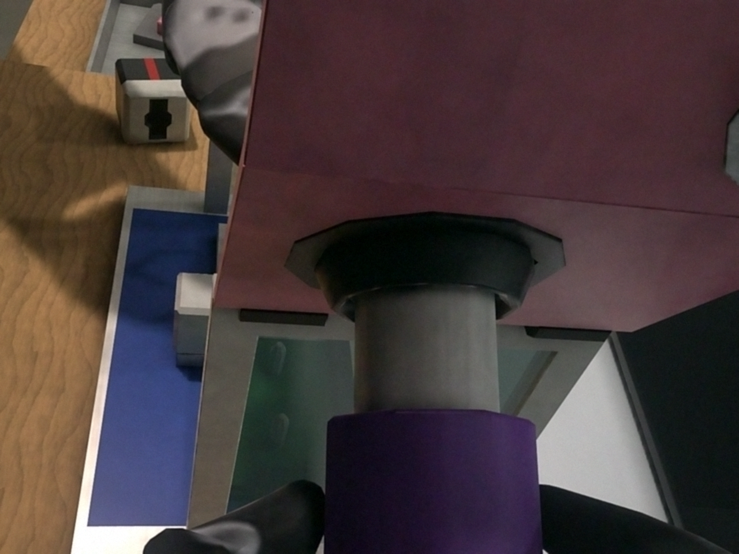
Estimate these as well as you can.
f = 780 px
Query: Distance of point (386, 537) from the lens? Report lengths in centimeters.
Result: ~11.1 centimeters
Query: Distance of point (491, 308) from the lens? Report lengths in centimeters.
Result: ~13.3 centimeters
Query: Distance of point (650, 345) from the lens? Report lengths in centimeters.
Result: ~39.3 centimeters
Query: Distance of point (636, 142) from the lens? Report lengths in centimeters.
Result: ~10.5 centimeters
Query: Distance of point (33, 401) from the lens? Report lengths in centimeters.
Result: ~31.3 centimeters
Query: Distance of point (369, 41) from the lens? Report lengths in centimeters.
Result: ~8.8 centimeters
